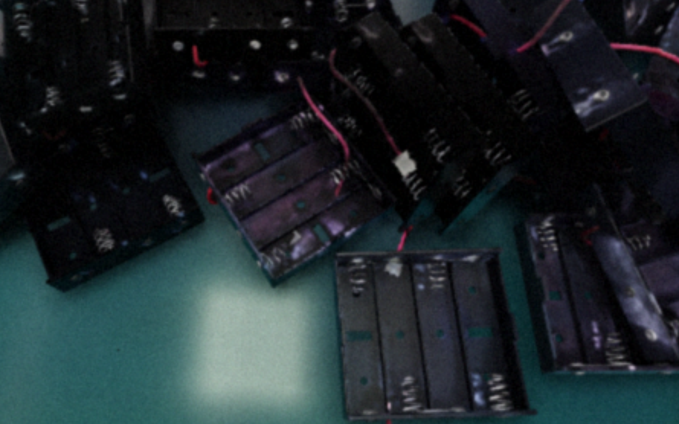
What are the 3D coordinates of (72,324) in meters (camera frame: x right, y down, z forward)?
(-0.104, 0.043, 0.177)

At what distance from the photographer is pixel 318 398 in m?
0.18

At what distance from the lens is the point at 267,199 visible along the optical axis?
0.20m

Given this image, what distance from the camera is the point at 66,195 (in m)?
0.19

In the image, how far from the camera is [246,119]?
0.22 metres

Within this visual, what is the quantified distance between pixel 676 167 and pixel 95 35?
0.20m

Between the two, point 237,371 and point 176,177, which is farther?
point 176,177

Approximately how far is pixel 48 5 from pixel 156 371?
157 mm

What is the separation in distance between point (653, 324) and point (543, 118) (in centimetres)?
8.1

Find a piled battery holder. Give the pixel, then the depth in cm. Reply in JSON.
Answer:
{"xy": [141, 223], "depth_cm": 19.3}

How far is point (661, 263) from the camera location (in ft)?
0.64

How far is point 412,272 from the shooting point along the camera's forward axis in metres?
0.20

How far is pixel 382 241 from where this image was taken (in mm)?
204

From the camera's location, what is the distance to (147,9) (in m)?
0.22

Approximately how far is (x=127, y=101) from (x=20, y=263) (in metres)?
0.08

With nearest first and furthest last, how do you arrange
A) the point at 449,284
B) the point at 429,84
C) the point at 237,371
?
the point at 429,84 < the point at 237,371 < the point at 449,284

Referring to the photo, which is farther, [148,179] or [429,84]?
[148,179]

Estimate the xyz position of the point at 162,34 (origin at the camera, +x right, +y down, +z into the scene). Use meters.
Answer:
(-0.068, -0.068, 0.178)
